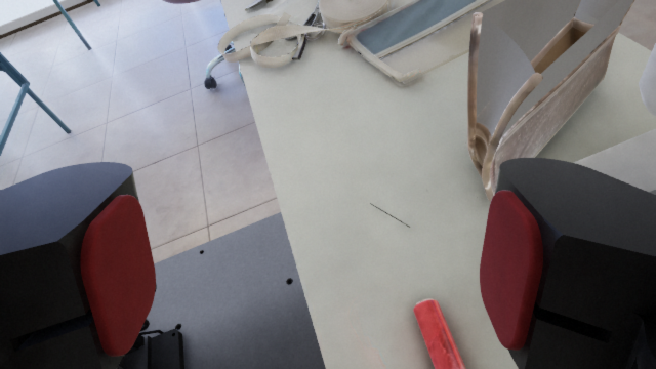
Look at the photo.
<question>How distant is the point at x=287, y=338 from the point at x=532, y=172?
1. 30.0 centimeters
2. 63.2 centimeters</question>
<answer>2. 63.2 centimeters</answer>
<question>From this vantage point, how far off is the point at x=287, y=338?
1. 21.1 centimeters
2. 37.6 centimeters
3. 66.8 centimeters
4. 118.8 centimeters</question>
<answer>3. 66.8 centimeters</answer>
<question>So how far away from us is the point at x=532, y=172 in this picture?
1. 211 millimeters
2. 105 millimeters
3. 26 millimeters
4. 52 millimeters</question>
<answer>2. 105 millimeters</answer>
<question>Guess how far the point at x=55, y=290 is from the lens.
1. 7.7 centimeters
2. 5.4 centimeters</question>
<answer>1. 7.7 centimeters</answer>
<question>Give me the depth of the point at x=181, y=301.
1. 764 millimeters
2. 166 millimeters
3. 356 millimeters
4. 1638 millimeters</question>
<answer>1. 764 millimeters</answer>
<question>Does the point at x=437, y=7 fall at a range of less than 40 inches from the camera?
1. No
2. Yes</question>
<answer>2. Yes</answer>
